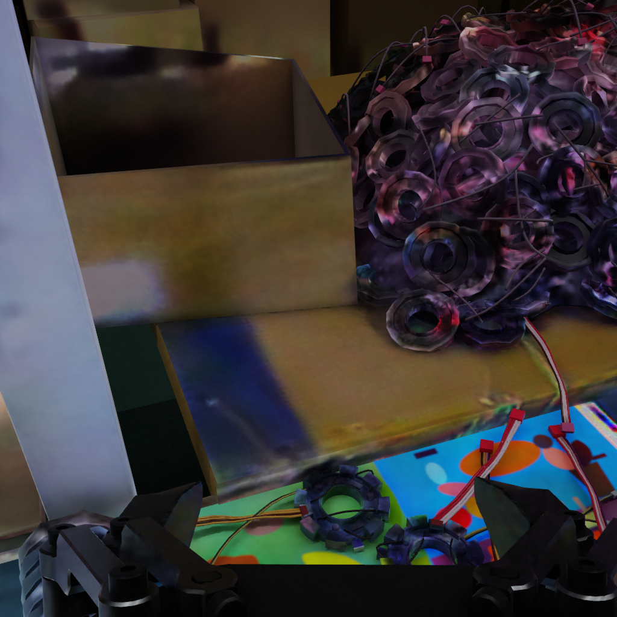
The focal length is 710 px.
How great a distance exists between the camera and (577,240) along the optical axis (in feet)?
2.032

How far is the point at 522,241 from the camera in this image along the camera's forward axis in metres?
0.621

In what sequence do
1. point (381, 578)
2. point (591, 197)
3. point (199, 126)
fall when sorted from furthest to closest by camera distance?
point (199, 126) → point (591, 197) → point (381, 578)

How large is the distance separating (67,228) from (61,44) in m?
0.477

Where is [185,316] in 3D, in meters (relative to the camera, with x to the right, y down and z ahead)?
(-0.107, 0.007, 0.623)

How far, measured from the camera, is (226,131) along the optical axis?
33.44 inches

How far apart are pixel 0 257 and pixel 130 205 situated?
0.209 meters

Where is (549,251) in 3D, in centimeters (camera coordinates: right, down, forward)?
(20.5, -4.8, 60.7)

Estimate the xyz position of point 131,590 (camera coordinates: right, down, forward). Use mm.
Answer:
(-29, 46, 118)

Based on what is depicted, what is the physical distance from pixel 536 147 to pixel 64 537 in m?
0.565

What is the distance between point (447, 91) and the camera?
2.187 feet

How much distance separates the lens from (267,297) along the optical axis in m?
0.623

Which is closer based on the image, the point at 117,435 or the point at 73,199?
the point at 117,435

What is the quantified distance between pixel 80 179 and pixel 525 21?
18.32 inches

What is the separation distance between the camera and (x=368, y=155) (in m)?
0.695

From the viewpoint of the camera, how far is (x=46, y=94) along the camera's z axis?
0.765m

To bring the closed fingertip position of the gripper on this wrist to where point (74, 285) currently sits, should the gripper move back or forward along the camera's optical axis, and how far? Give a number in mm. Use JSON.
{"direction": "forward", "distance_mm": 140}

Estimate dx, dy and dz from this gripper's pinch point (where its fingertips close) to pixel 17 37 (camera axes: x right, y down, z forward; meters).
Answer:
(-0.134, -0.174, 0.070)

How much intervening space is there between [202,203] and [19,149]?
0.240 metres

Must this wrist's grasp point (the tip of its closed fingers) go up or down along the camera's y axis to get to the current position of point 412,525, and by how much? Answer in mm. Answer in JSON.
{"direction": "down", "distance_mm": 81}

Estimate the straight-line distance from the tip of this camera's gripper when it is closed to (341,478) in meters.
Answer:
0.267

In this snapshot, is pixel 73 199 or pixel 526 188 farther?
pixel 526 188

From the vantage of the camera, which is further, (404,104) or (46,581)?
(404,104)

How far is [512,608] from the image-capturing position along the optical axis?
0.119m

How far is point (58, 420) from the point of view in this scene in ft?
1.380

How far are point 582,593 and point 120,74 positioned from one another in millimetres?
777

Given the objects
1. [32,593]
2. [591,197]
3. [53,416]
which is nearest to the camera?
[32,593]
